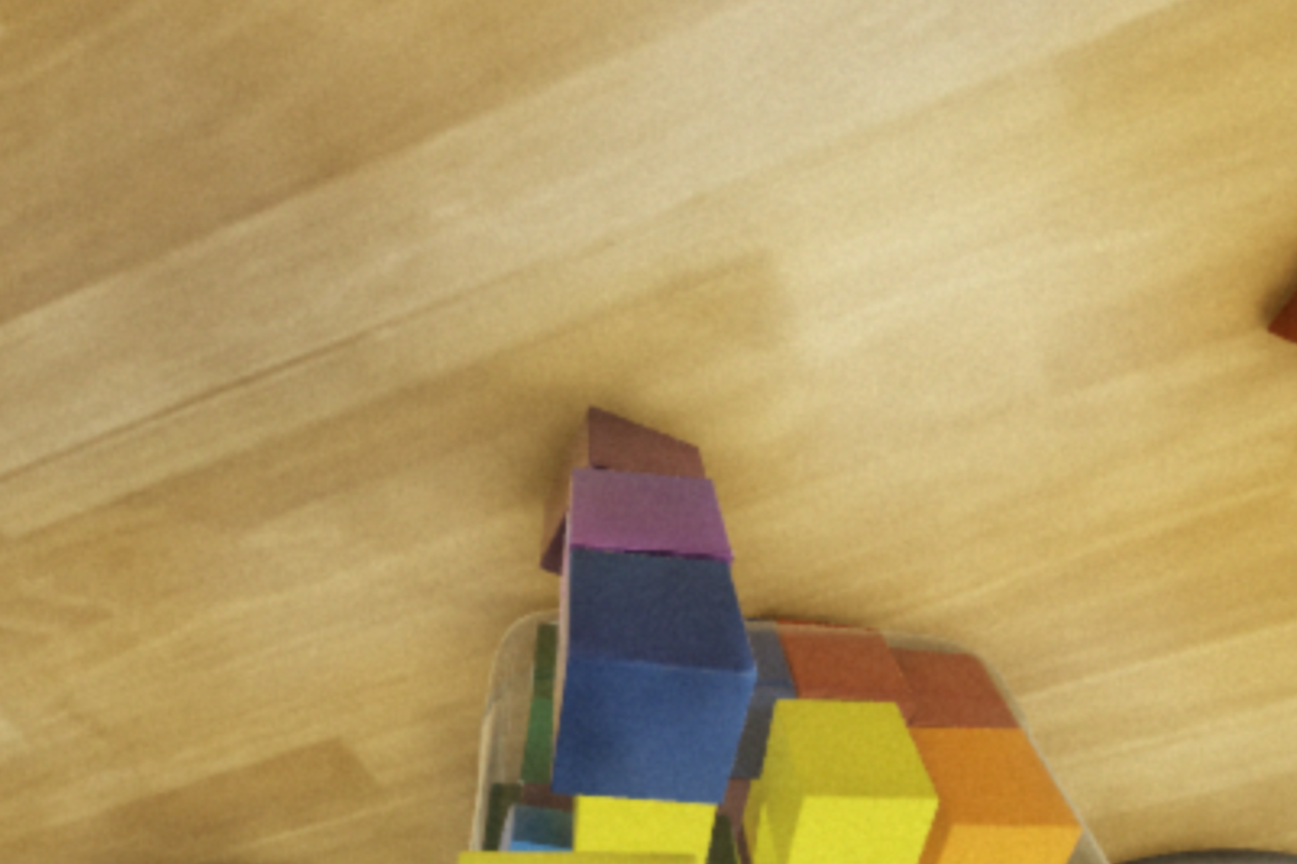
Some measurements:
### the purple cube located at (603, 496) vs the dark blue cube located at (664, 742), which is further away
purple cube

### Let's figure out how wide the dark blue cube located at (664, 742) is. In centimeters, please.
2.6

